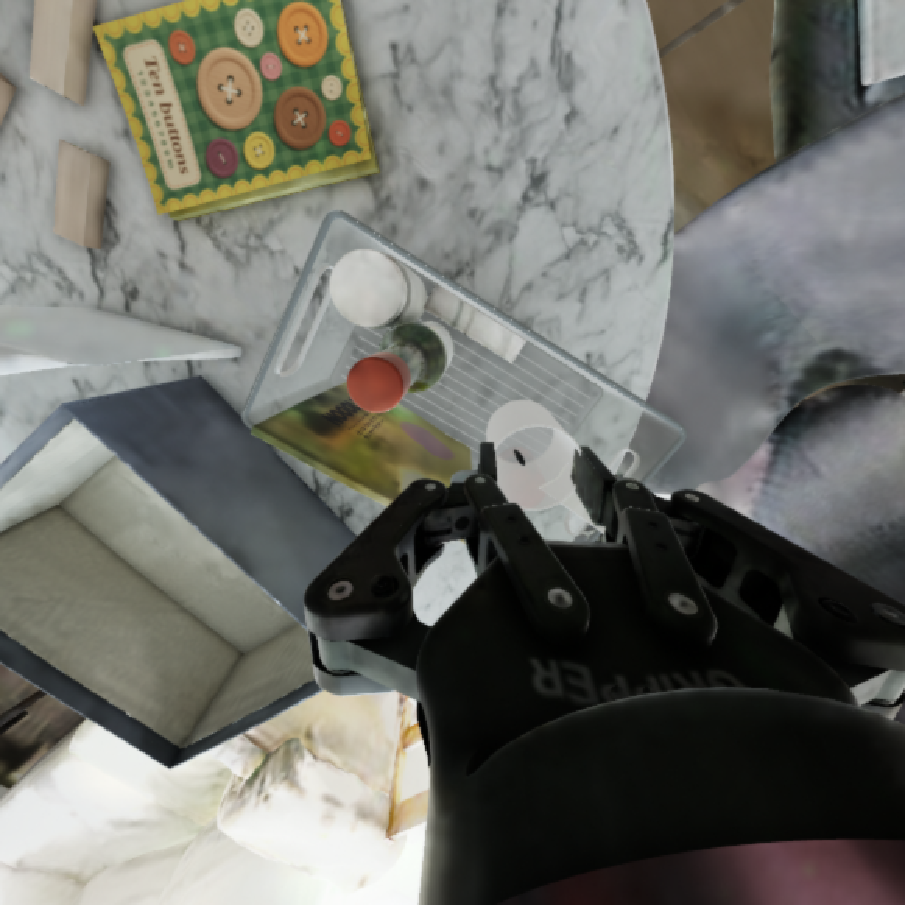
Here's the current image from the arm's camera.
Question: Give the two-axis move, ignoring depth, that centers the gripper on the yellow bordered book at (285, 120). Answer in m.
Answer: Left by 0.18 metres and up by 0.22 metres.

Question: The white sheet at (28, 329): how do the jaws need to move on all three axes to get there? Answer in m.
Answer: Left by 0.34 metres, up by 0.06 metres and forward by 0.07 metres.

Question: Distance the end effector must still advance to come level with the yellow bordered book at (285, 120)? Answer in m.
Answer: 0.15 metres.

